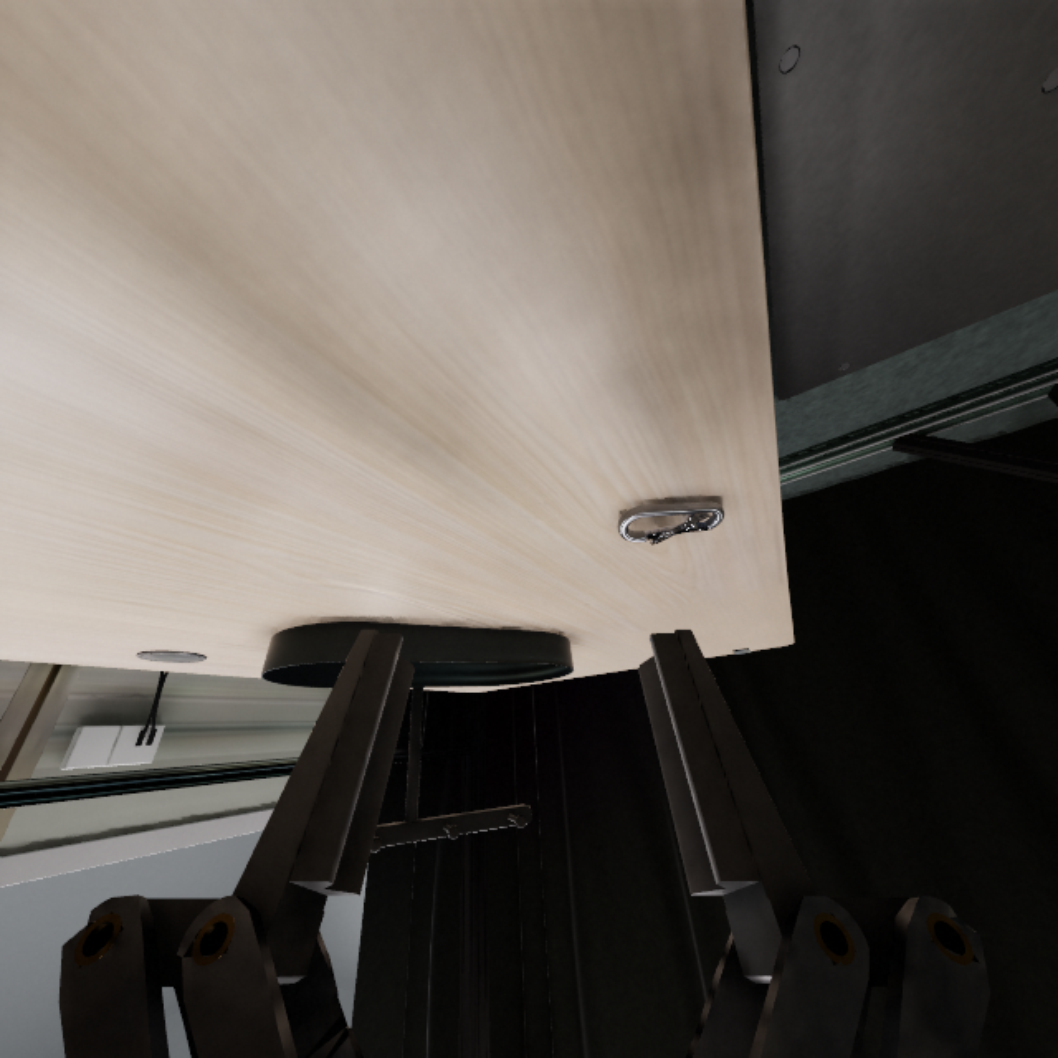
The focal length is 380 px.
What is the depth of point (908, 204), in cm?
26.6
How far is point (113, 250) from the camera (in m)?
0.077
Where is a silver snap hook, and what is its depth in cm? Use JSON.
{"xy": [714, 508], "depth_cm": 17.3}
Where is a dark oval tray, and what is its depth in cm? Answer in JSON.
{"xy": [521, 652], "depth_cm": 35.2}
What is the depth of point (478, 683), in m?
0.476
